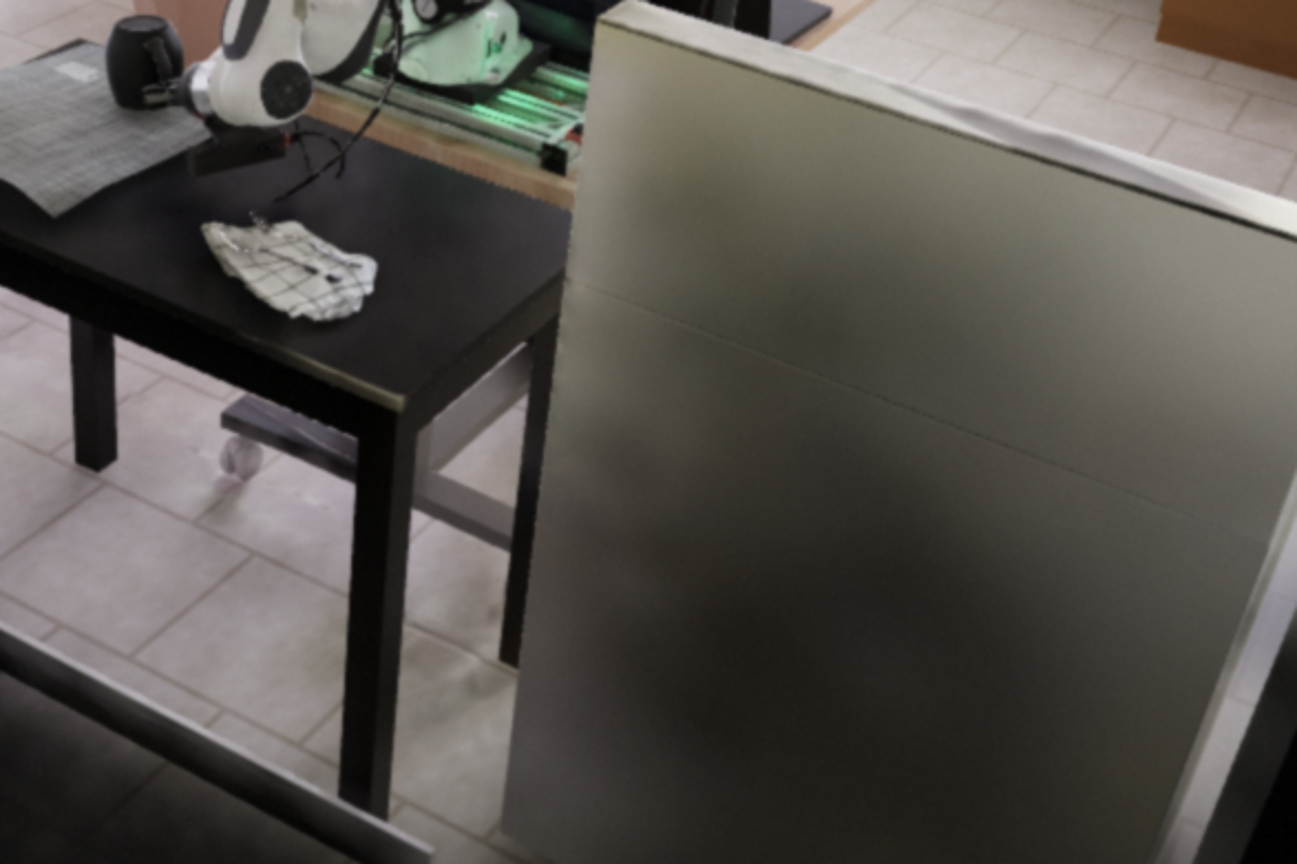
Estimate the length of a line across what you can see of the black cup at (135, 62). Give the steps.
True size ≈ 10.8 cm
Edges: (103, 62), (185, 62)
Size in the image = 185 − 103 = 82 px
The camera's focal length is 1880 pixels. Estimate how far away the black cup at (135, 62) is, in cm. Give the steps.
Depth = focal length × true size ÷ size in the image = 1880 × 10.8 ÷ 82 = 247.6 cm
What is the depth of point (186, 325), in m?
2.22
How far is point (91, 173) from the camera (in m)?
2.38
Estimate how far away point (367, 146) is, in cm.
257.2
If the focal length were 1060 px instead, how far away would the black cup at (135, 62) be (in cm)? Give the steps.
Depth = focal length × true size ÷ size in the image = 1060 × 10.8 ÷ 82 = 139.6 cm
